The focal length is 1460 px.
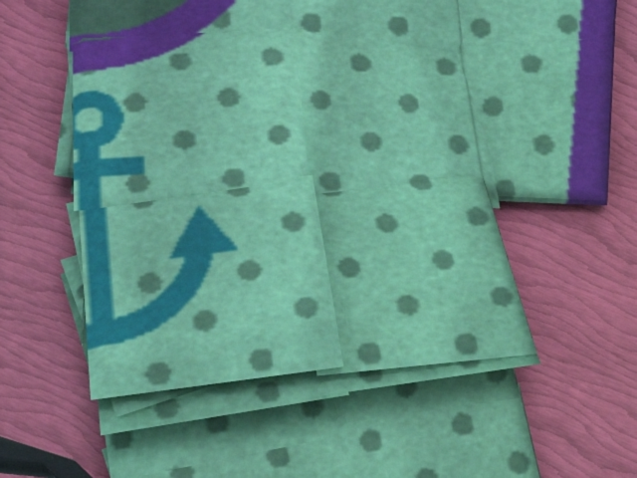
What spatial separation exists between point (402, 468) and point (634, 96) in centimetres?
18.2

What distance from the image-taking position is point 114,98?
562 millimetres

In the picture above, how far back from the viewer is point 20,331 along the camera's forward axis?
0.56 meters

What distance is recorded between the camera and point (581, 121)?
586 millimetres

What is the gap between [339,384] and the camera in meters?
0.52

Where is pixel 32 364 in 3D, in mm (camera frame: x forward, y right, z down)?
(562, -110, 48)

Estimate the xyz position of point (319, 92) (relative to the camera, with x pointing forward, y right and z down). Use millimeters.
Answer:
(571, 1, -58)

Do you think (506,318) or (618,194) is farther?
(618,194)

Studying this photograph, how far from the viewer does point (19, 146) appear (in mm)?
585

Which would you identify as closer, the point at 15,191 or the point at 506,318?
the point at 506,318

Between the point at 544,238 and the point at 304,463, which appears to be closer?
the point at 304,463

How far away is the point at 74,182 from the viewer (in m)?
0.55

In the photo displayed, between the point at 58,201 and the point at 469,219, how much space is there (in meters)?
0.16

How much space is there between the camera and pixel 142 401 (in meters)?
0.51

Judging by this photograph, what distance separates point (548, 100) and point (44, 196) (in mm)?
206

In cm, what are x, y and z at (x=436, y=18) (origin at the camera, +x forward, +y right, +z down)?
(59.7, 4.8, -9.0)

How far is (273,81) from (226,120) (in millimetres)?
26

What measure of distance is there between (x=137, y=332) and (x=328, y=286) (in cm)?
7.0

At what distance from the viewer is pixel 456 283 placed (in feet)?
1.76

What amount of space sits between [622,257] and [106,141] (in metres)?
0.21

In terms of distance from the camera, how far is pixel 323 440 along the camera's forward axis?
54.4 centimetres
